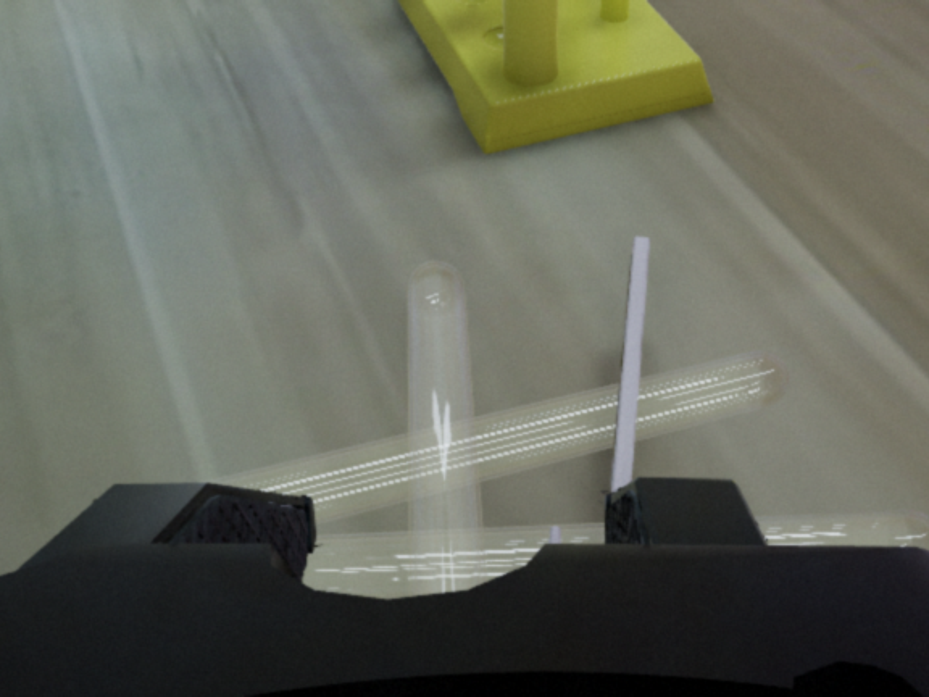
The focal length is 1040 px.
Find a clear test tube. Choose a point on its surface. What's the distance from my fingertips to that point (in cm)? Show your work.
Where the fingertips would meet: at (445, 518), depth: about 10.4 cm
Clear test tube: at (436, 509), depth: about 19.5 cm
Ahead = object depth - fingertip depth = 19.5 - 10.4 = 9.1 cm
Right of the fingertips: about -1.0 cm
Down from the fingertips: about 1.3 cm
Total distance = sqrt(ahead^2 + right^2 + down^2) = sqrt(9.1^2 + (-1.0)^2 + 1.3^2) = 9.2 cm
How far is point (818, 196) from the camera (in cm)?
30.7
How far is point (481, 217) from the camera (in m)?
0.30
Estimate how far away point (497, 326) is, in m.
0.27
